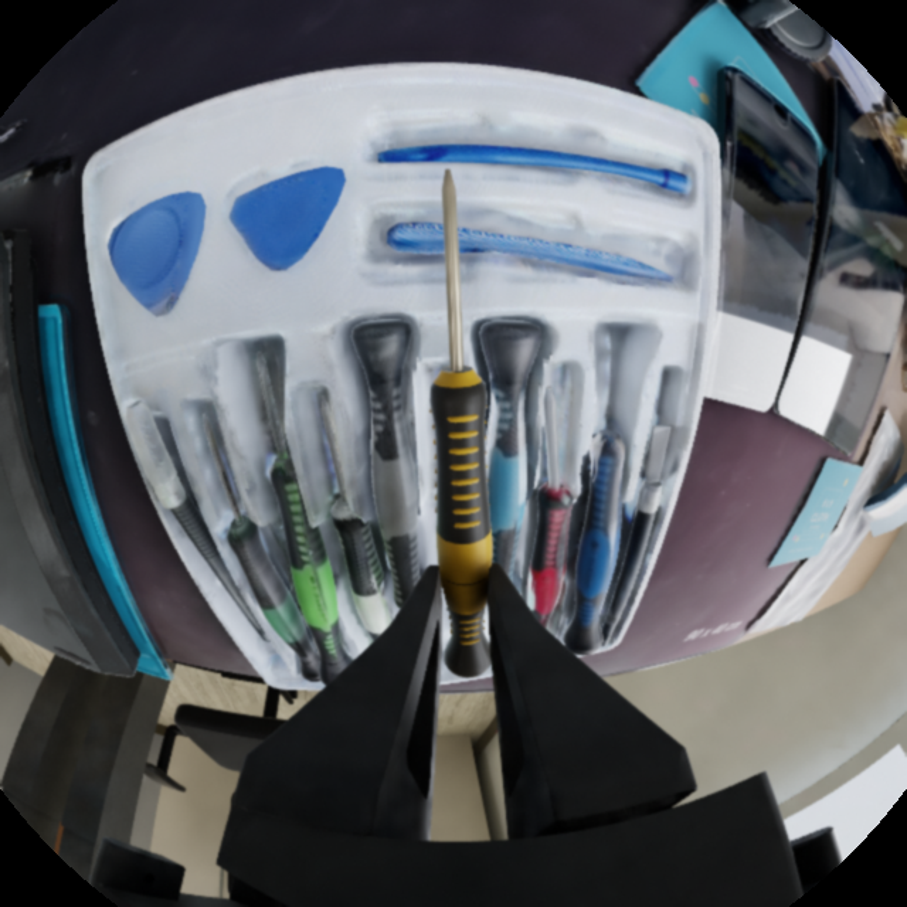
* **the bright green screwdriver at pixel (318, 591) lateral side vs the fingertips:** Left
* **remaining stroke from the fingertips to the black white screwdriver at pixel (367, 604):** 1.5 cm
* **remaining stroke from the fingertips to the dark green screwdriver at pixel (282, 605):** 1.0 cm
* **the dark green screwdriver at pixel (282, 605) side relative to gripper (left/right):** Left
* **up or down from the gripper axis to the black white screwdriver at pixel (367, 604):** Down
